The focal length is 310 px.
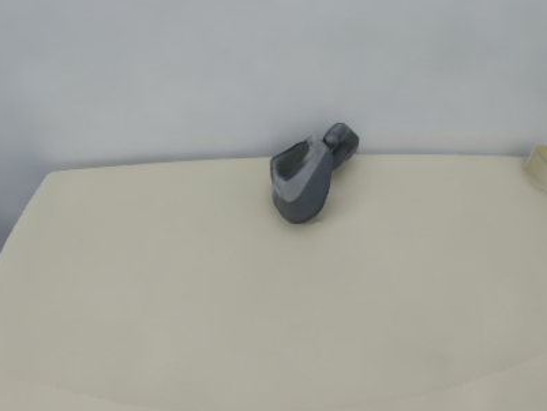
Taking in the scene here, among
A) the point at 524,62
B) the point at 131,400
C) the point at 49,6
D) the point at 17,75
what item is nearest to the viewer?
the point at 131,400

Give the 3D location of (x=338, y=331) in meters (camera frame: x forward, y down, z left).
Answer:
(0.306, 0.135, -0.066)

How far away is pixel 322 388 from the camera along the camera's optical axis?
0.26 m

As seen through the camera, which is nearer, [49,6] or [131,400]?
[131,400]

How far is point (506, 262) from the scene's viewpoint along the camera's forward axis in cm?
33.6

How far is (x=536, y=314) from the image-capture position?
0.894 ft

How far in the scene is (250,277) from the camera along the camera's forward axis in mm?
363

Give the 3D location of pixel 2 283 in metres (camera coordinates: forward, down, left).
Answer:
(0.355, 0.125, 0.445)

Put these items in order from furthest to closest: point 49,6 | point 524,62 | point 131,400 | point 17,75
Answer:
point 17,75 > point 524,62 > point 49,6 > point 131,400

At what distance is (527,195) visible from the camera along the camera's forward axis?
426 millimetres

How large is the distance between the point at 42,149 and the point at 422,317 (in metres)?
0.74

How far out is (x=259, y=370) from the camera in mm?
281

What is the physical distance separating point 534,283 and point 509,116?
35.2cm

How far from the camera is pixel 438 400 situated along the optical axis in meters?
0.23

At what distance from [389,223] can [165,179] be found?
366 mm

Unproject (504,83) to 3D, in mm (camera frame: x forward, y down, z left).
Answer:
(420, -225, -415)

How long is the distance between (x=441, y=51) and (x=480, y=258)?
32.9 centimetres

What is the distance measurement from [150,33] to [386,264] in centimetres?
46.9

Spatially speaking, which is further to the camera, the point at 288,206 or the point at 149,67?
the point at 149,67

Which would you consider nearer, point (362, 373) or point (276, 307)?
point (362, 373)

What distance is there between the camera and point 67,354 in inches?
11.36

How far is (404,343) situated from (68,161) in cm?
67.8

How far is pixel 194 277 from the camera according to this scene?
36.6 cm
